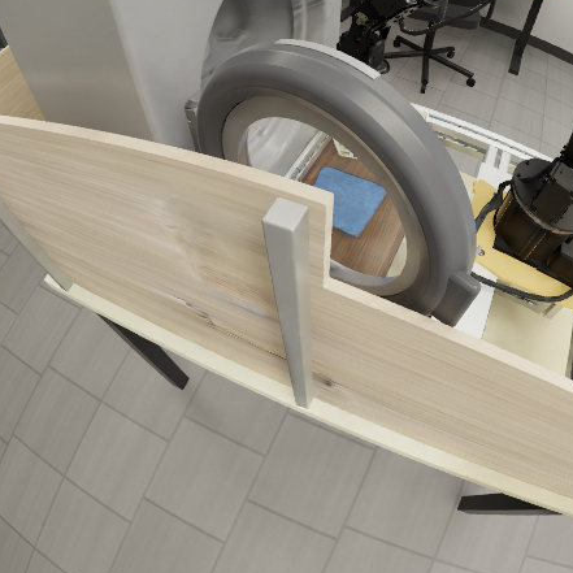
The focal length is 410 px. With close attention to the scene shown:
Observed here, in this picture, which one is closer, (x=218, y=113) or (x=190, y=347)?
(x=218, y=113)

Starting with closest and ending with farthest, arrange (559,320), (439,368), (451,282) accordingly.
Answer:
(451,282)
(439,368)
(559,320)

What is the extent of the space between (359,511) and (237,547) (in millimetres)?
391

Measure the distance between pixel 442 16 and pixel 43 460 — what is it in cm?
258.4

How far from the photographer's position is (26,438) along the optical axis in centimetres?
124.5

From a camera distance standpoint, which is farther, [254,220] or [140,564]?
[140,564]

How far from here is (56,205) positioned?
395 millimetres

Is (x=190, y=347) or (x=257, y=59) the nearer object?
(x=257, y=59)

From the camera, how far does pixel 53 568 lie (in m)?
1.01

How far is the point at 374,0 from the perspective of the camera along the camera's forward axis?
0.31 m

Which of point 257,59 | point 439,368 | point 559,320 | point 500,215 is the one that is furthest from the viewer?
point 559,320

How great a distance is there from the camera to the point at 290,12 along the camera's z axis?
1.441 feet

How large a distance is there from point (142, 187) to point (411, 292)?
20.5 cm

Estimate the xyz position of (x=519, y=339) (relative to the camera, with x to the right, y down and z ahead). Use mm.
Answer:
(371, 79, 575)

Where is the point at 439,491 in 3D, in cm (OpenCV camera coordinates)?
(46.3, 62.8, 107.7)

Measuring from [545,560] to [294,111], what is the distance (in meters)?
1.45

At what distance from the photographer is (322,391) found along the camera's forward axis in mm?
506

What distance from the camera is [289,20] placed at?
0.45 metres

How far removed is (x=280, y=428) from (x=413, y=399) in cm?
91.5

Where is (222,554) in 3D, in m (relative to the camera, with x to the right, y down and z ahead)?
(-0.217, 0.790, 1.033)

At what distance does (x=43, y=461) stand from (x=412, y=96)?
2440 mm

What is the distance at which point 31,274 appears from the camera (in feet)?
5.27

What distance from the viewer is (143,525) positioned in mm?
1086
